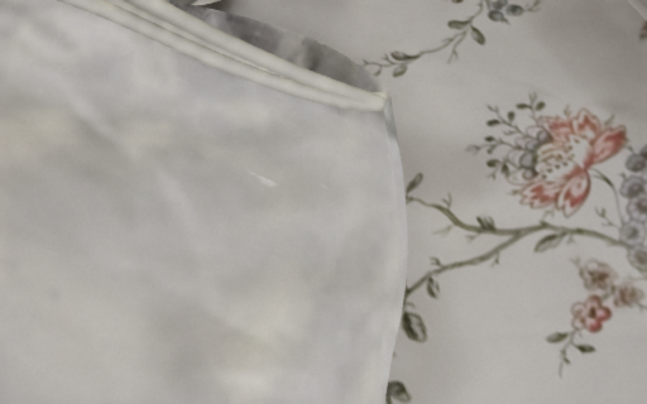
| the spot at (240, 104) distance to camera | 14 cm |
| camera depth of the spot at (547, 85) | 22 cm |
| the spot at (326, 94) camera distance | 15 cm |
| the spot at (355, 226) depth value | 14 cm |
| the spot at (478, 106) depth from viewpoint | 22 cm |
| sensor-to-spot at (195, 219) distance | 12 cm |
| depth reading for the spot at (28, 48) | 12 cm |
